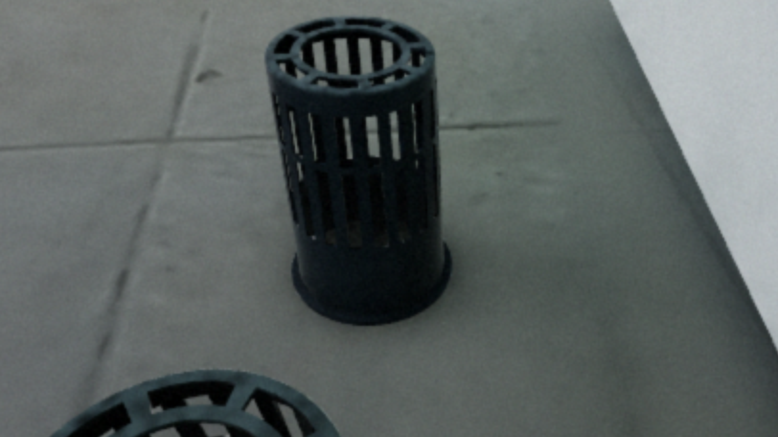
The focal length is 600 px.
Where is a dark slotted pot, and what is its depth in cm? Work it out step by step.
Pixel: (336, 196)
Edges: (344, 15), (383, 323)
Apparent span = √((383 - 344)² + (323 - 15)²) = 310 px
Actual span ≈ 12.9 cm
Distance from the camera = focal length · actual span / apparent span = 600 · 12.9 / 310 = 25.0 cm
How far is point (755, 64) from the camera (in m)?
0.253
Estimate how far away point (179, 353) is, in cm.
25.9
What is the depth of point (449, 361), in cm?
26.4
